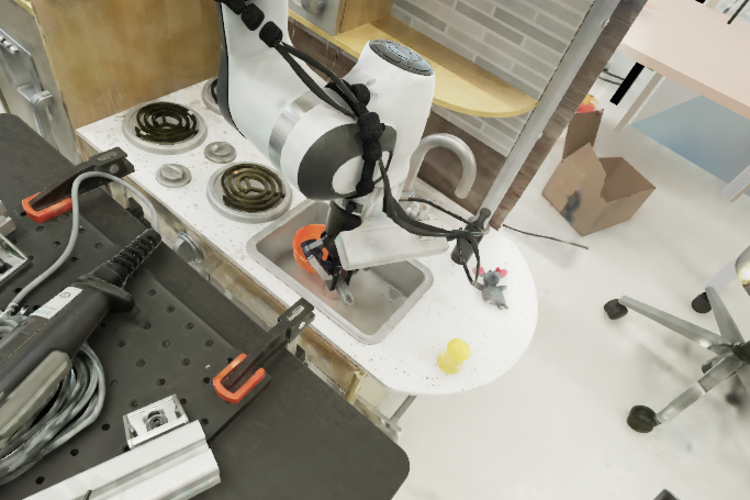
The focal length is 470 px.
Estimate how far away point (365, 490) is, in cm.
38.6
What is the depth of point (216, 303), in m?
0.459
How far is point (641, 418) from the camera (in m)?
1.297
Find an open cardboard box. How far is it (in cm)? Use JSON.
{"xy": [577, 177], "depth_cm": 174.3}
